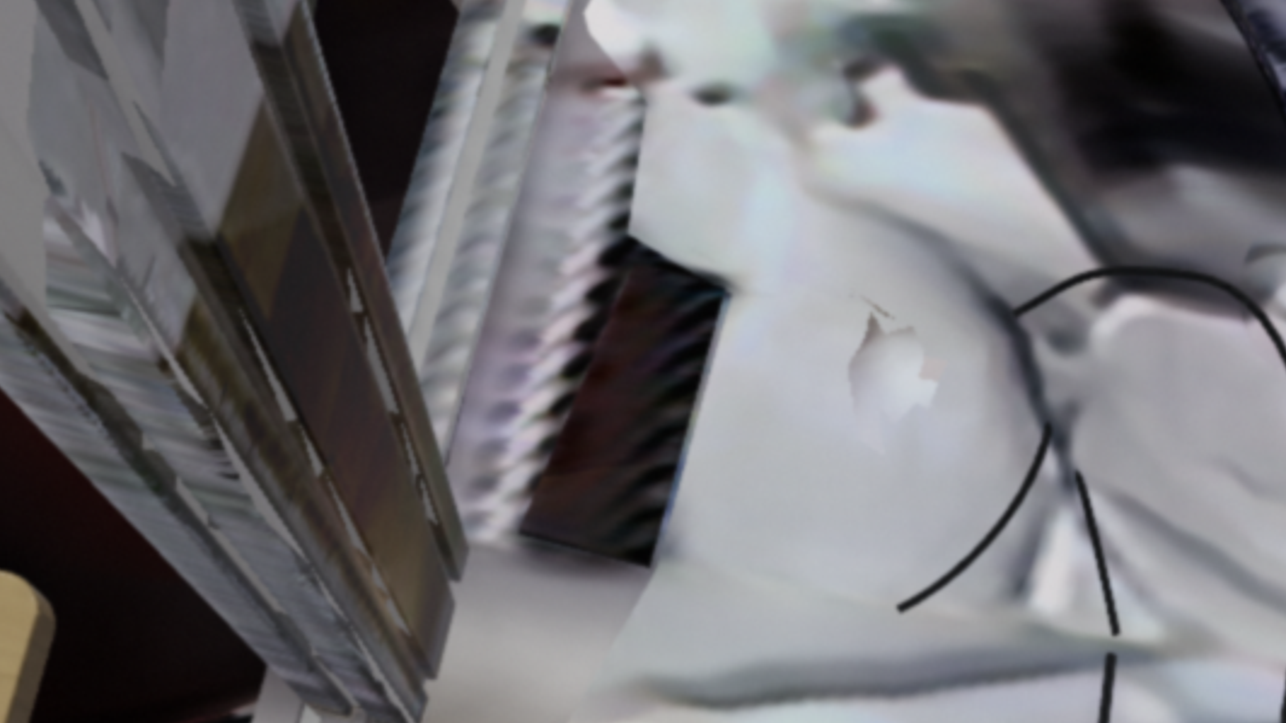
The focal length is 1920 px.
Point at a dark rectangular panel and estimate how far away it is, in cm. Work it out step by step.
Position in the image: (617, 482)
Edge pixels: (584, 551), (660, 271)
Size in the image = sqrt((660 - 584)**2 + (551 - 271)**2) = 290 px
True size ~ 11.4 cm
Depth = focal length * true size / size in the image = 1920 * 11.4 / 290 = 75.5 cm
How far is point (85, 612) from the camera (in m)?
1.363
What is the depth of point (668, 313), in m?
0.728
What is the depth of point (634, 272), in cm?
73.0
